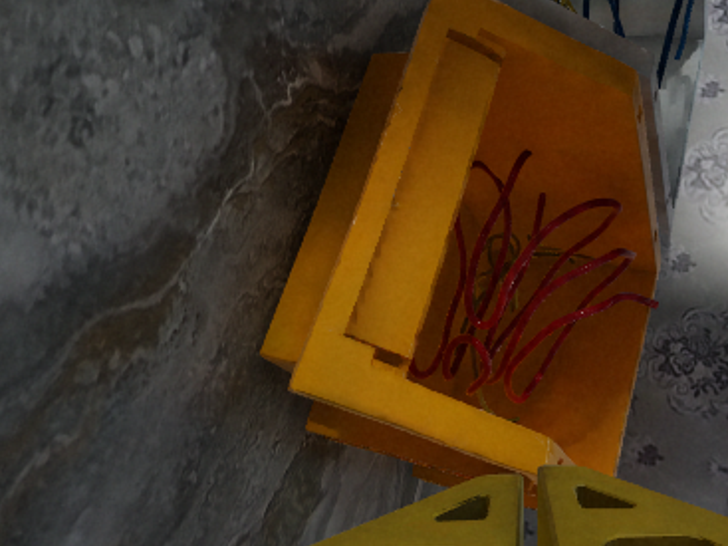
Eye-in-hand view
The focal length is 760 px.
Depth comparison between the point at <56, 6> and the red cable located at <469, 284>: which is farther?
The red cable located at <469, 284> is more distant.
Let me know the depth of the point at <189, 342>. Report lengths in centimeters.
About 18.6 cm from the camera.
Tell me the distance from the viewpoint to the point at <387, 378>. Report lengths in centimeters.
Depth: 17.9 cm.
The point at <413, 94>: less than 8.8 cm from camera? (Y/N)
N
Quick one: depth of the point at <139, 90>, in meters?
About 0.162 m.
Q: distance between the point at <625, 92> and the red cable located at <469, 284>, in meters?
roughly 0.080 m
